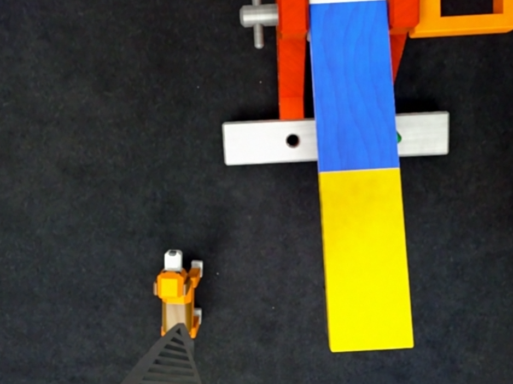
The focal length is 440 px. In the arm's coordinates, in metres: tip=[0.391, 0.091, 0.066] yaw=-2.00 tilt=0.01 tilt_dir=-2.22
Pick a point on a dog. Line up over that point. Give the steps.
Dog: at (174, 296)
Going straight down, the gripper lands at: (271, 258)
Offset right in the picture: about -0.038 m
Offset up in the picture: about -0.003 m
Picture right, in the arm's axes = (cos(yaw), sin(yaw)) = (cos(-2.00), sin(-2.00)) = (-0.416, -0.909)
Picture up, in the arm's axes = (-sin(yaw), cos(yaw)) = (0.909, -0.416)
Move = offset right * picture right + offset up * picture up = -0.038 * (-0.416, -0.909) + (-0.003) * (0.909, -0.416) = (0.013, 0.036) m
New position = tip + move = (0.391, 0.091) + (0.013, 0.036) = (0.404, 0.127) m
Length of the move = sqrt(0.013^2 + 0.036^2) = 0.038 m
Lined up to begin with (within 0.02 m)? 0.038 >= 0.02, so no
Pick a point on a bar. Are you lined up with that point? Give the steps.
Bar: at (254, 135)
Going straight down, the gripper lands at: (271, 258)
Offset right in the picture: about -0.007 m
Offset up in the picture: about 0.058 m
Picture right, in the arm's axes = (cos(yaw), sin(yaw)) = (cos(-2.00), sin(-2.00)) = (-0.416, -0.909)
Picture up, in the arm's axes = (-sin(yaw), cos(yaw)) = (0.909, -0.416)
Move = offset right * picture right + offset up * picture up = -0.007 * (-0.416, -0.909) + 0.058 * (0.909, -0.416) = (0.056, -0.018) m
New position = tip + move = (0.391, 0.091) + (0.056, -0.018) = (0.447, 0.073) m
Length of the move = sqrt(0.056^2 + (-0.018)^2) = 0.059 m
Lined up (within 0.02 m)? 0.059 >= 0.02, so no
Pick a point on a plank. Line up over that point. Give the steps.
Plank: at (365, 322)
Going straight down, the gripper lands at: (271, 258)
Offset right in the picture: about 0.030 m
Offset up in the picture: about 0.003 m
Picture right, in the arm's axes = (cos(yaw), sin(yaw)) = (cos(-2.00), sin(-2.00)) = (-0.416, -0.909)
Picture up, in the arm's axes = (-sin(yaw), cos(yaw)) = (0.909, -0.416)
Move = offset right * picture right + offset up * picture up = 0.030 * (-0.416, -0.909) + 0.003 * (0.909, -0.416) = (-0.010, -0.029) m
New position = tip + move = (0.391, 0.091) + (-0.010, -0.029) = (0.381, 0.062) m
Length of the move = sqrt((-0.010)^2 + (-0.029)^2) = 0.031 m
Lined up to begin with (within 0.02 m)? 0.031 >= 0.02, so no
